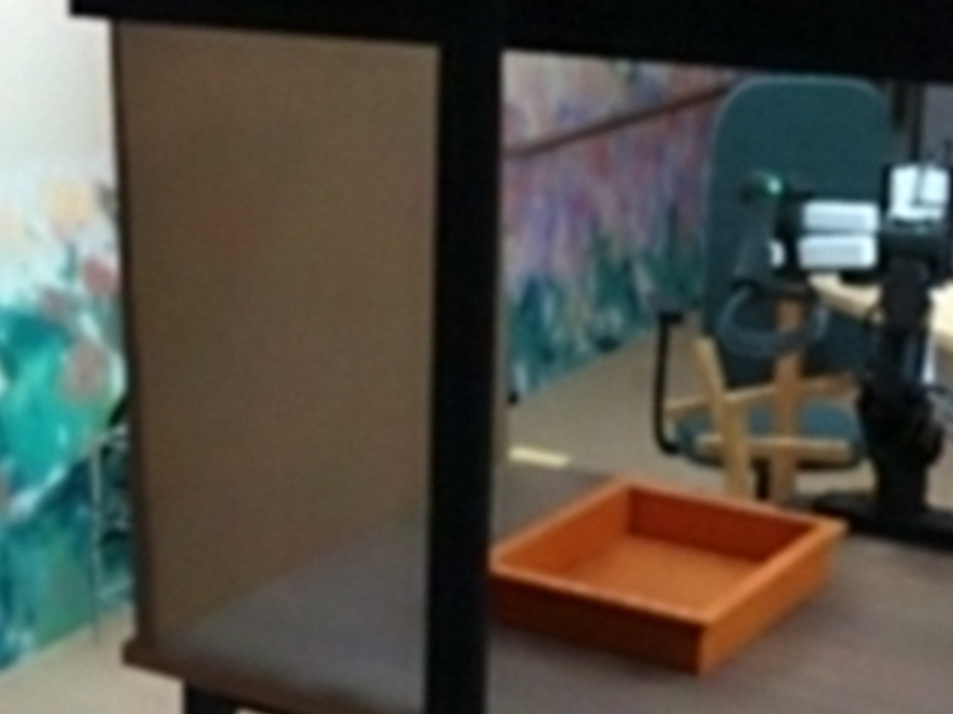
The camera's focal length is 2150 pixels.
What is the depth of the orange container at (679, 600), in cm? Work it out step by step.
Physical size: about 32.8 cm
Opposite edges: (499, 544), (795, 604)
Apparent size = sqrt((795 - 499)^2 + (604 - 544)^2) = 302 px
Depth = focal length * physical size / apparent size = 2150 * 32.8 / 302 = 233.5 cm
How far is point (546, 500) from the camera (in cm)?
271.8
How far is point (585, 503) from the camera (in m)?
2.500
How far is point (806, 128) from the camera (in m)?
3.730
